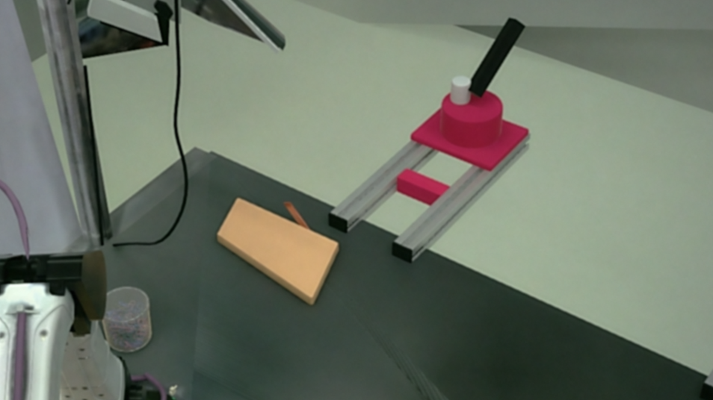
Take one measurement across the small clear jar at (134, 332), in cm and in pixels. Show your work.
Real span ≈ 5.5 cm
Endpoints: (106, 338), (150, 329)
Span in the image = sqrt((150 - 106)^2 + (338 - 329)^2) = 45 px
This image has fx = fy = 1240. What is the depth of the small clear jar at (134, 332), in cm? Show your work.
Depth = focal length * real span / span in the image = 1240 * 5.5 / 45 = 151.6 cm
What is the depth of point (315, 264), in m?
1.61
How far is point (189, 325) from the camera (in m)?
1.56
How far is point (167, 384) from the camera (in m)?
1.48
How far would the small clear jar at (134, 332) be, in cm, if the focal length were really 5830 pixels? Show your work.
Depth = focal length * real span / span in the image = 5830 * 5.5 / 45 = 712.6 cm
